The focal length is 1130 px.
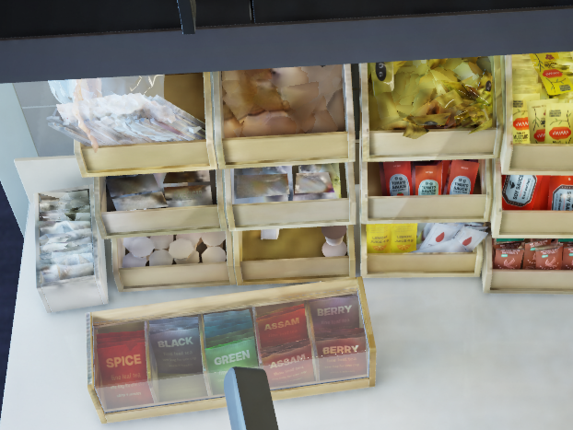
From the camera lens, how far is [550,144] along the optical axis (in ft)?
4.270

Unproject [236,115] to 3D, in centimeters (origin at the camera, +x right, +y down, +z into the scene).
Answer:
(-6.0, -11.9, 135.6)

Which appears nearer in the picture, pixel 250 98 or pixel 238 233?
pixel 250 98

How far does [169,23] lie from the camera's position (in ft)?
3.106

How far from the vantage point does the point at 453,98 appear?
1.317 m

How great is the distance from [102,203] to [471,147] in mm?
474

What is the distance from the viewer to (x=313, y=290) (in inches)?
57.12

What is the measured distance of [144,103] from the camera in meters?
1.245

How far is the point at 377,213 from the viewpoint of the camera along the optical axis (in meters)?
1.455

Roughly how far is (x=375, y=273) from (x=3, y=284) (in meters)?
1.333

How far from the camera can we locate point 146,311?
56.87 inches

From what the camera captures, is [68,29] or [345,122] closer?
[68,29]

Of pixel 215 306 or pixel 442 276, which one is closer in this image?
pixel 215 306

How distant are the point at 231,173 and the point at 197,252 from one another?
165 mm

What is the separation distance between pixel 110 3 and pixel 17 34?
0.088 meters

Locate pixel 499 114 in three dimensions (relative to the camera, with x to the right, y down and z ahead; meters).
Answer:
(0.249, -0.117, 1.320)

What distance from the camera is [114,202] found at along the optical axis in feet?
4.772
